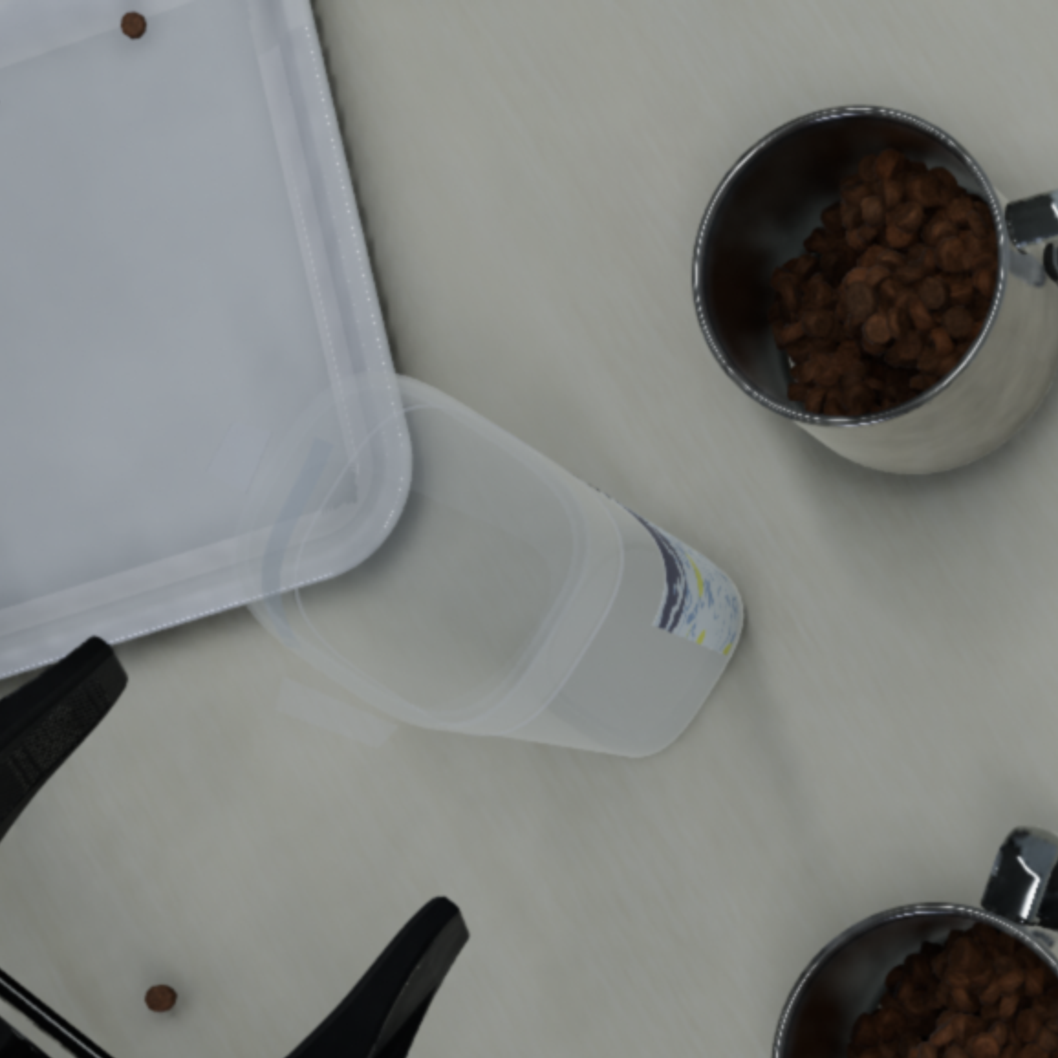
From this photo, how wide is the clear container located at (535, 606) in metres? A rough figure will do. around 0.07 m
